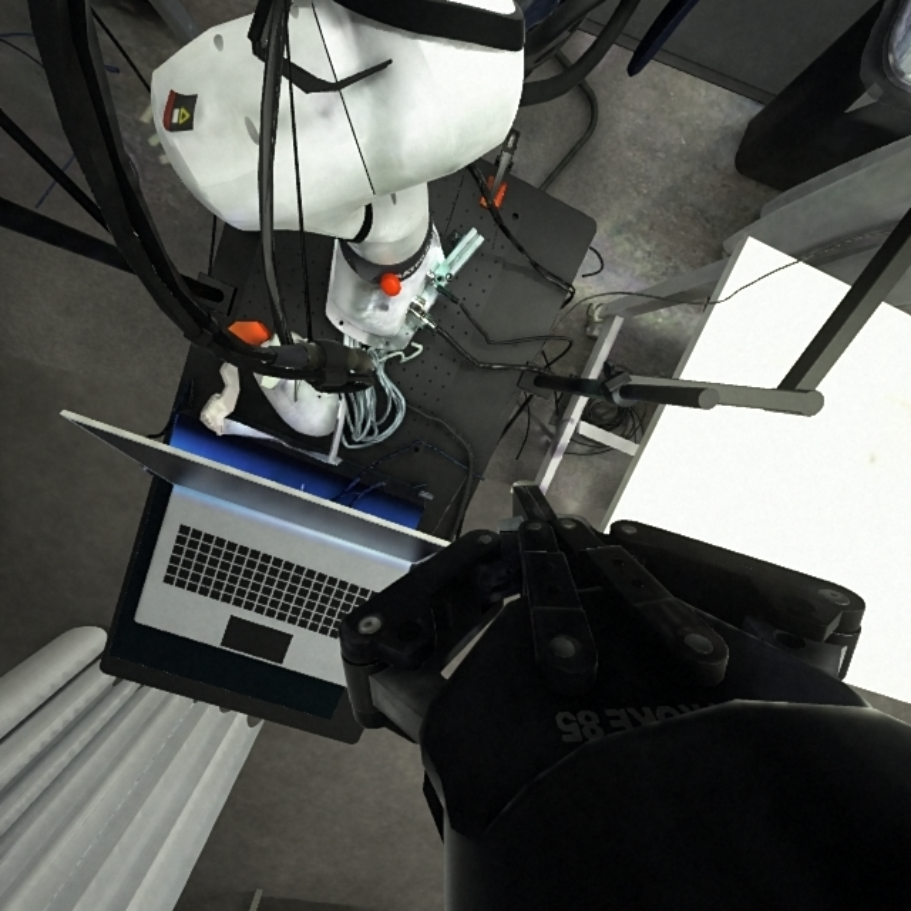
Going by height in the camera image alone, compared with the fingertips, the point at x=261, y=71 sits higher.
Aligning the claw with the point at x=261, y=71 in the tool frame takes 0.14 m left and 0.22 m up.
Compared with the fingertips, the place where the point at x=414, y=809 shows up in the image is lower.
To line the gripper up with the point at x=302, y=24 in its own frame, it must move 0.25 m up.
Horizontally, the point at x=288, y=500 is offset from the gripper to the left.
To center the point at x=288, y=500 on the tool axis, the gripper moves 0.21 m left and 0.10 m down.
